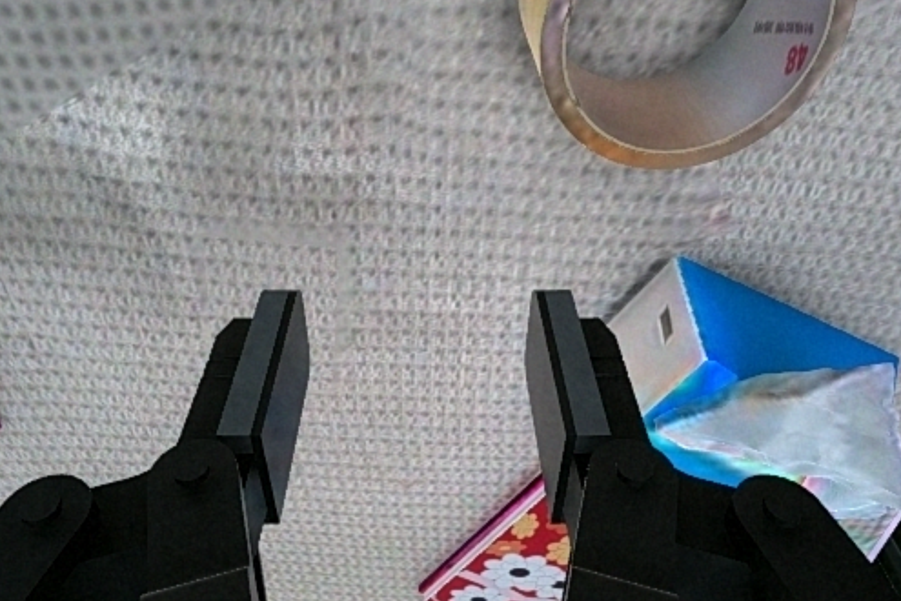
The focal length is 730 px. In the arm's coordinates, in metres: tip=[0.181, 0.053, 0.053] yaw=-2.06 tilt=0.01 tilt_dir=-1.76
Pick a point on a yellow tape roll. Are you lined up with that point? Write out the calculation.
Yellow tape roll: pixel (716, 121)
Going straight down, the gripper lands at: (419, 51)
Error right in the picture ≈ 0.095 m
Error up in the picture ≈ -0.008 m
Picture right, in the arm's axes = (cos(yaw), sin(yaw)) = (cos(-2.06), sin(-2.06)) = (-0.470, -0.883)
Picture up, in the arm's axes = (-sin(yaw), cos(yaw)) = (0.883, -0.470)
Move = error right · picture right + error up · picture up = 0.095 · (-0.470, -0.883) + (-0.008) · (0.883, -0.470) = (-0.052, -0.080) m
Goal = tip + move = (0.181, 0.053) + (-0.052, -0.080) = (0.129, -0.027) m
Length of the move = √((-0.052)² + (-0.080)²) = 0.095 m
Lined up (within 0.02 m)? 0.095 ≥ 0.02, so no
